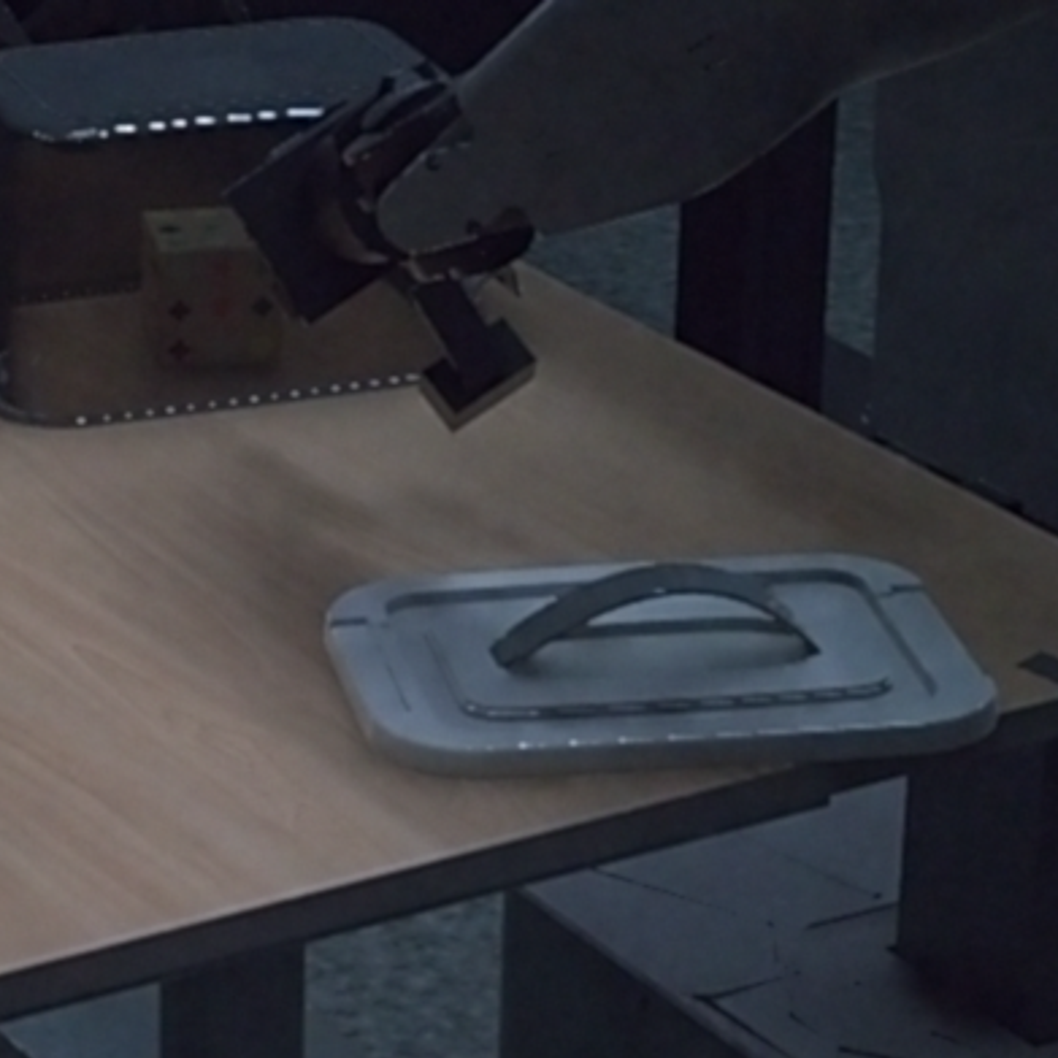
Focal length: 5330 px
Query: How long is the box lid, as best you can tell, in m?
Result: 0.24 meters
